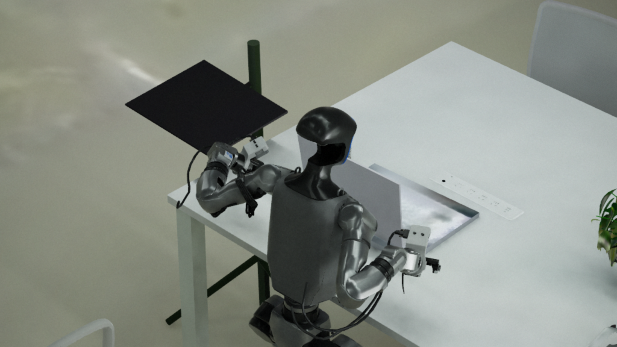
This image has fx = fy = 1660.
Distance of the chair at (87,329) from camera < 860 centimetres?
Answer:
yes
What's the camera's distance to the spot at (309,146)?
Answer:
431 centimetres
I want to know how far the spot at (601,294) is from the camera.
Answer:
418 centimetres
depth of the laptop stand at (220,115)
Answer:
464 centimetres
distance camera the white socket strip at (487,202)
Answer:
451 centimetres
